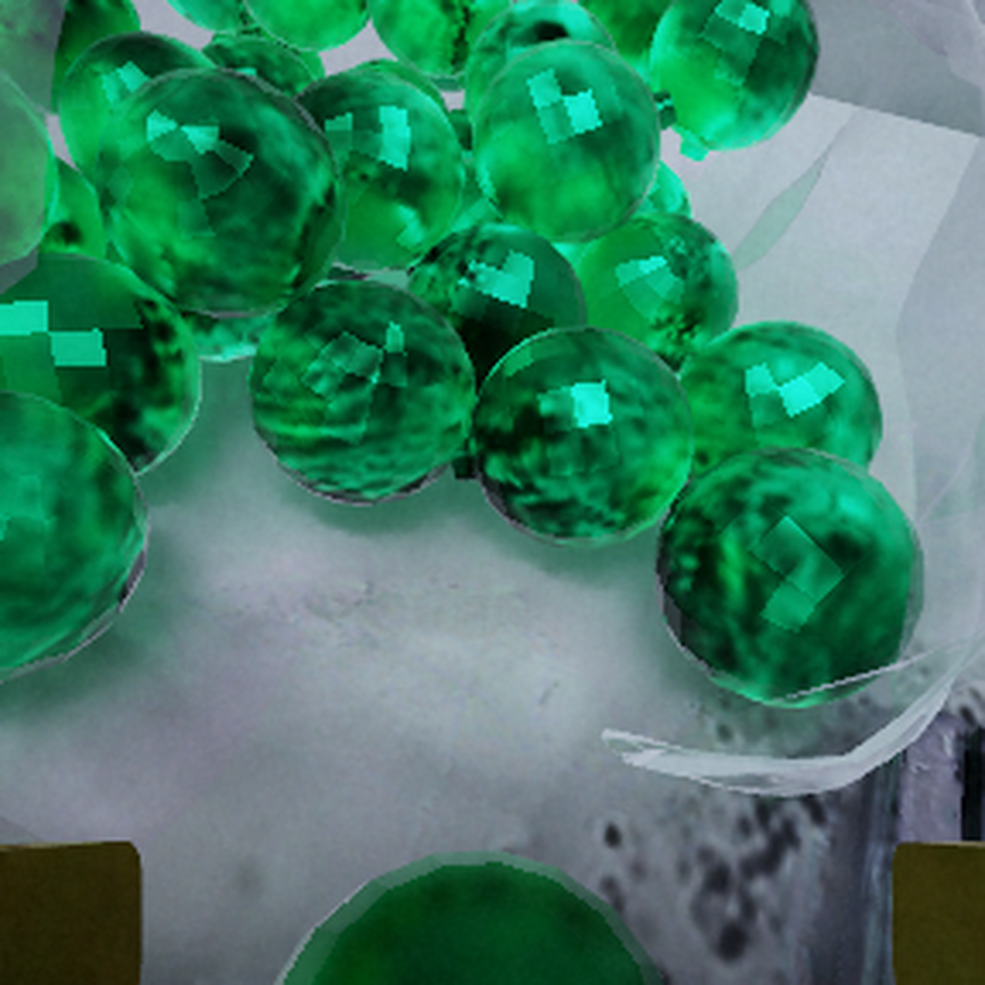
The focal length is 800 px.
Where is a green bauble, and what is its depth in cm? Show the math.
Pixel: (241, 169)
Opposite edges: (155, 290), (285, 96)
Apparent size = √((285 − 155)² + (290 − 96)²) = 234 px
True size ≈ 4.8 cm
Distance = focal length × true size / apparent size = 800 × 4.8 / 234 = 16.4 cm
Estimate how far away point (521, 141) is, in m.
0.196
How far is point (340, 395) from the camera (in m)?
0.159
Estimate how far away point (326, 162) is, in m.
0.167
